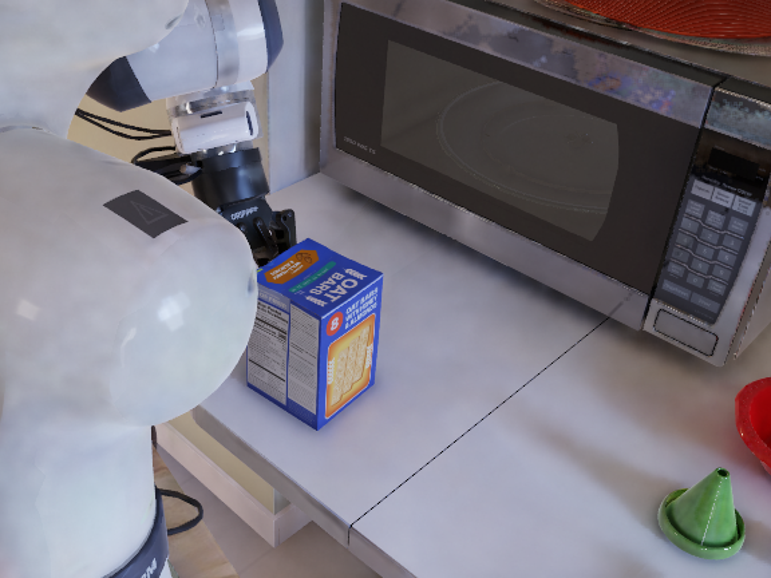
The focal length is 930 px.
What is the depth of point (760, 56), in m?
0.857
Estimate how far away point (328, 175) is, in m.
1.214
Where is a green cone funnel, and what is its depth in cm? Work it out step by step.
Position in the image: (715, 530)
Edges: (669, 539), (734, 507)
Span in the image = √((734 - 669)² + (539 - 507)²) = 72 px
True span ≈ 5.9 cm
Distance = focal length · true span / span in the image = 930 · 5.9 / 72 = 76.2 cm
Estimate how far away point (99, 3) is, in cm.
36.7
